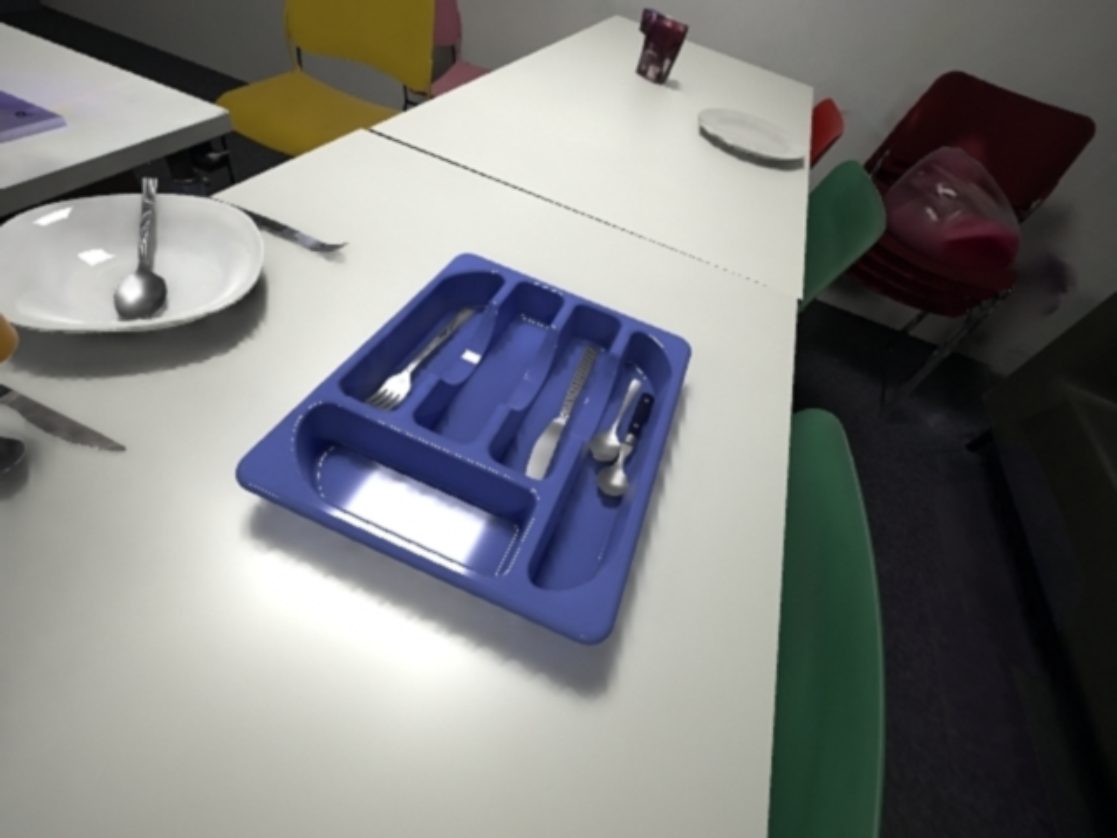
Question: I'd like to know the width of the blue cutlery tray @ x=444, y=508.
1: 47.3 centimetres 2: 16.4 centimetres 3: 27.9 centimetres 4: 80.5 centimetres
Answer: 3

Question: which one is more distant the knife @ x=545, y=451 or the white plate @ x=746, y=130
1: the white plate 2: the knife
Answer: 1

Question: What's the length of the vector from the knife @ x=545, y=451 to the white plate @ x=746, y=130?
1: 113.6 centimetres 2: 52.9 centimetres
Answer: 1

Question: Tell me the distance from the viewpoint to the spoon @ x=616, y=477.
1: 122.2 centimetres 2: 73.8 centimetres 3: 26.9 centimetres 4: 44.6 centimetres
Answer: 4

